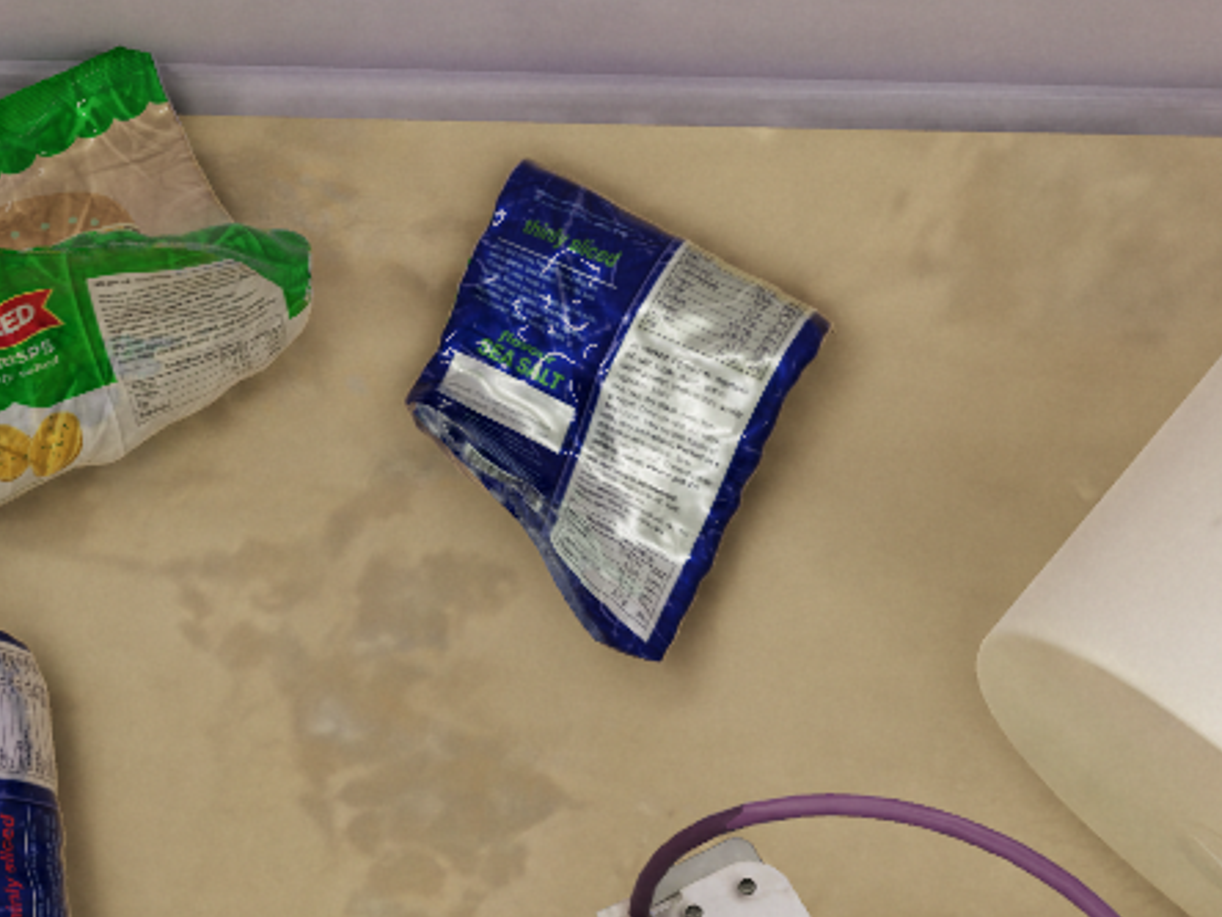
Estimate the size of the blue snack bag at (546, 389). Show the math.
Real size ~ 13.0 cm
Edge pixels: (440, 334), (742, 491)
Size in pixels = sqrt((742 - 440)**2 + (491 - 334)**2) = 340 px
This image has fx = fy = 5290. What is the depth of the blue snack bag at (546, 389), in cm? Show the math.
Depth = focal length * real size / size in pixels = 5290 * 13.0 / 340 = 202.3 cm
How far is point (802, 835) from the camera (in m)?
1.968
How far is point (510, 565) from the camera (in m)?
1.998
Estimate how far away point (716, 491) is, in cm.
197.6
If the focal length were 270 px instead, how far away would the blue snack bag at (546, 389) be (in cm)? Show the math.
Depth = focal length * real size / size in pixels = 270 * 13.0 / 340 = 10.3 cm
